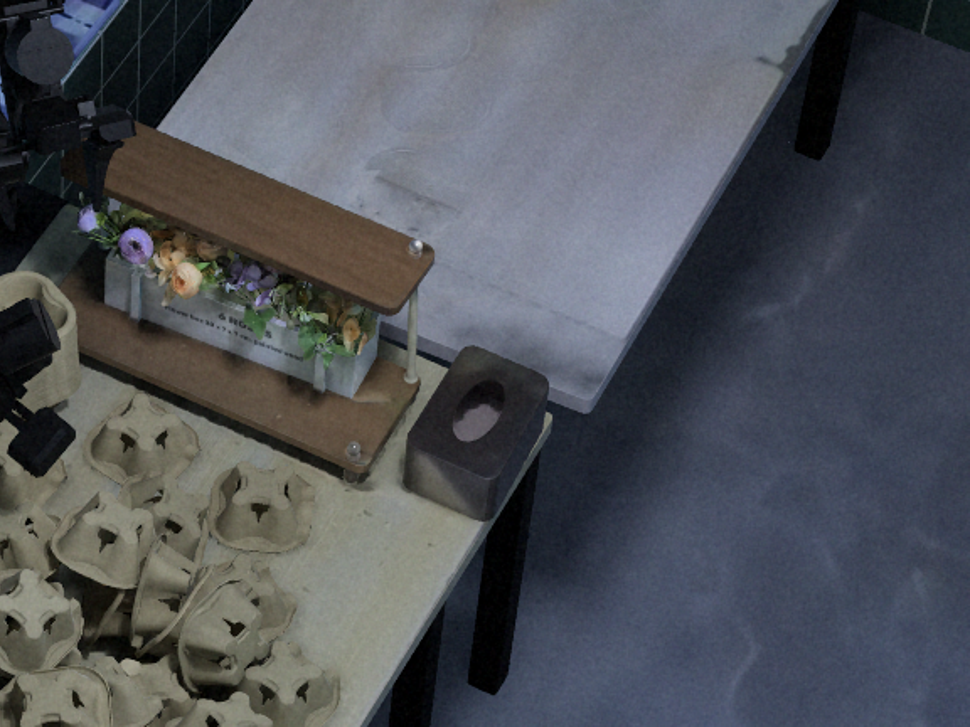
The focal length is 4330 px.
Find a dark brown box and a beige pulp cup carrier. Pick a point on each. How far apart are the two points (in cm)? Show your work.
Dark brown box: pixel (469, 429), depth ≈ 463.0 cm
Beige pulp cup carrier: pixel (288, 529), depth ≈ 450.8 cm
Gap in the image plane ≈ 21.7 cm
Depth gap = 463.0 - 450.8 = 12.2 cm
Distance = √(gap in the image plane² + depth gap²) = √(21.7² + 12.2²) = 24.9 cm
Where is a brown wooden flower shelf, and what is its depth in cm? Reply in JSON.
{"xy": [379, 275], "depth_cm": 444.5}
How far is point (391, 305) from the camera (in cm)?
441.9
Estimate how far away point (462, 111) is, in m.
4.928
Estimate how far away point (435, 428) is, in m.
4.539
